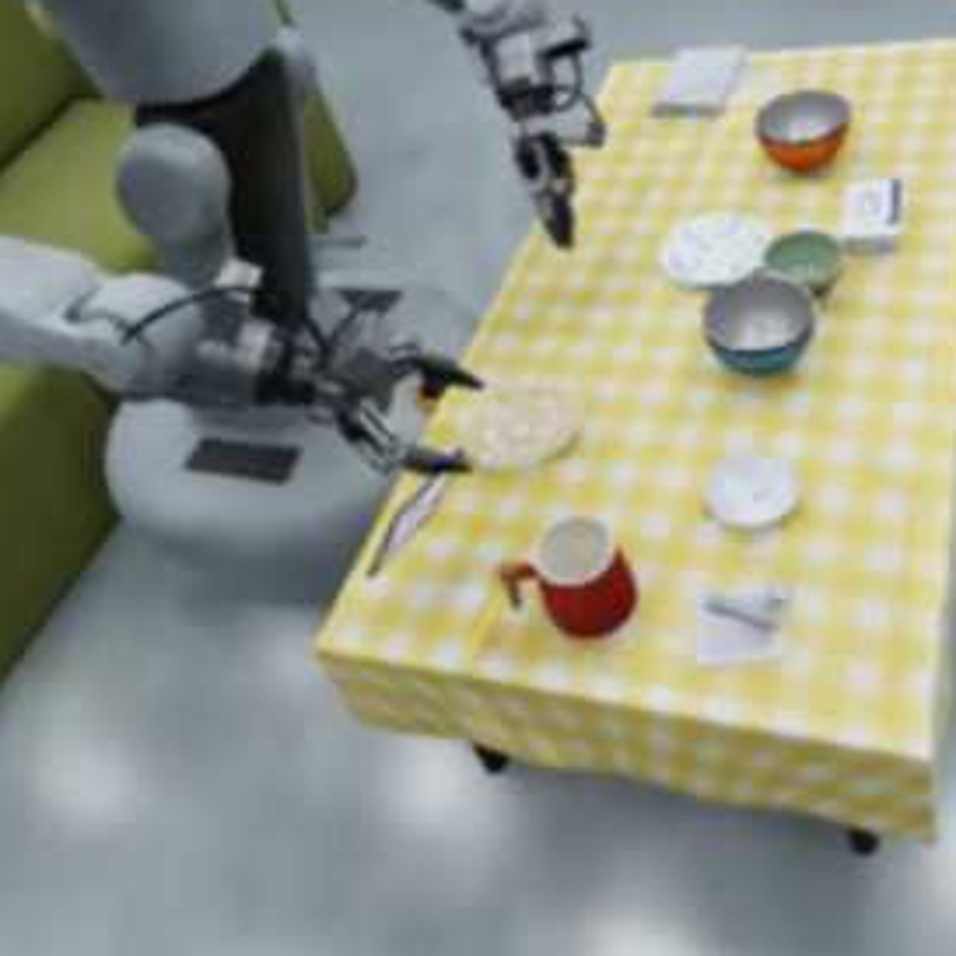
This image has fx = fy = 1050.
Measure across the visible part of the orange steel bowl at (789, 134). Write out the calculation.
True span ≈ 11.5 cm
Edges: (759, 141), (850, 119)
Span in the image = √((850 − 759)² + (141 − 119)²) = 94 px
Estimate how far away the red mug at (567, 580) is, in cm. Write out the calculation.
True span ≈ 10.8 cm
Edges: (543, 532), (596, 637)
Span in the image = √((596 − 543)² + (637 − 532)²) = 118 px
Depth = focal length × true span / span in the image = 1050 × 10.8 / 118 = 96.1 cm
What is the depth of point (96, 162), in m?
2.02
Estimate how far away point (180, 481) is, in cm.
147.9
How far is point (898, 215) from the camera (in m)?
1.25
